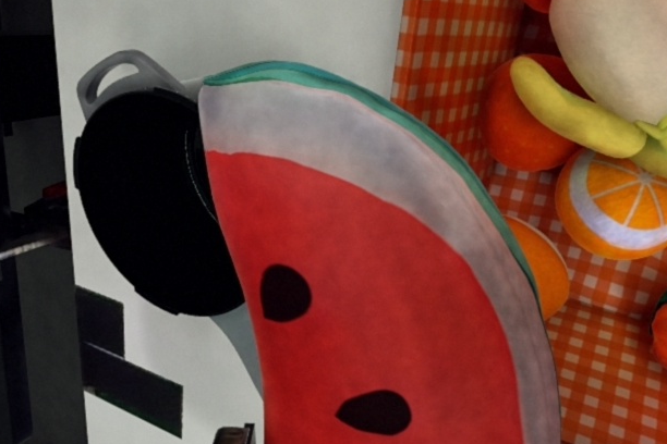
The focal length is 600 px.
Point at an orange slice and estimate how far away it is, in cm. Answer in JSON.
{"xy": [610, 196], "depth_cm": 22.1}
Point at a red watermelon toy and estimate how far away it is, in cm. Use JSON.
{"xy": [339, 192], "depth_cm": 8.1}
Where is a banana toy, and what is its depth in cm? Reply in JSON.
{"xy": [633, 19], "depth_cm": 18.4}
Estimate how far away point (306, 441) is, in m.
0.099
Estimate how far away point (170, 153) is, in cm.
35.9
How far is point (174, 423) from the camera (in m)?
0.469
